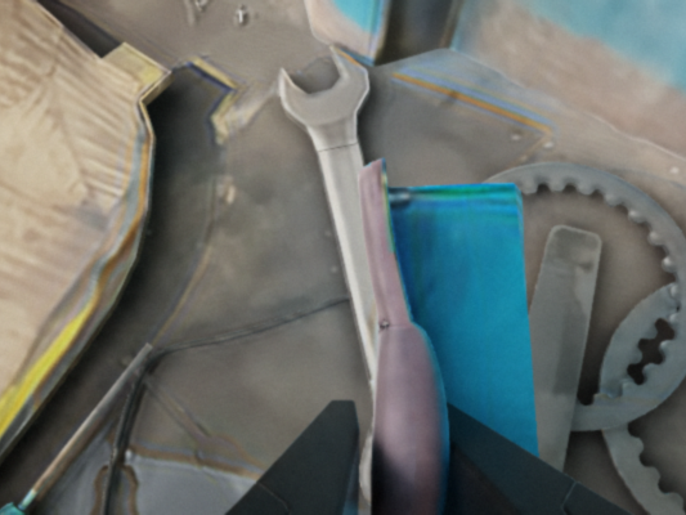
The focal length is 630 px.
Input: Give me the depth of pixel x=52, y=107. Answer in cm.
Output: 27.2 cm
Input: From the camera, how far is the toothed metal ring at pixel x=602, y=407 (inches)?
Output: 10.4 in
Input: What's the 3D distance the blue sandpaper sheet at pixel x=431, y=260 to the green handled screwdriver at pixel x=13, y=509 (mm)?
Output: 212 mm
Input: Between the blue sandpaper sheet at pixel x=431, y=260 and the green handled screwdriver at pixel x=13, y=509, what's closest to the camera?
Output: the blue sandpaper sheet
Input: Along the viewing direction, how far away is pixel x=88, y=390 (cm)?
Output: 26.9 cm
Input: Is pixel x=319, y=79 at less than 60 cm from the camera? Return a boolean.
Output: true
